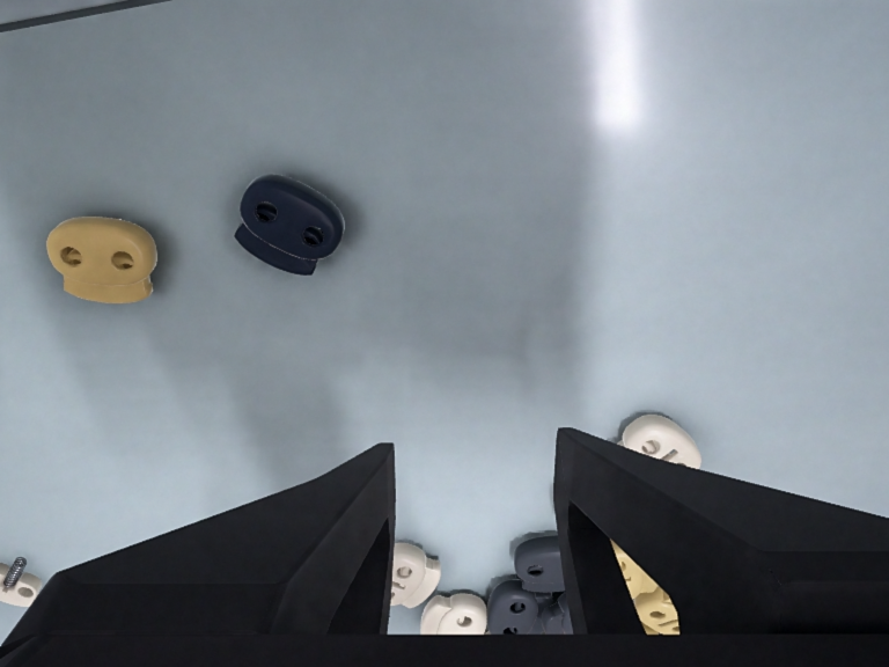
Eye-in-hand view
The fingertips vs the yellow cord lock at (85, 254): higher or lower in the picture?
lower
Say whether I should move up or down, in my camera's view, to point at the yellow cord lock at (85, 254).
up
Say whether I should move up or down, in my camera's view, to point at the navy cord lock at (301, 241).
up
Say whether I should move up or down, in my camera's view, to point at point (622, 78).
up
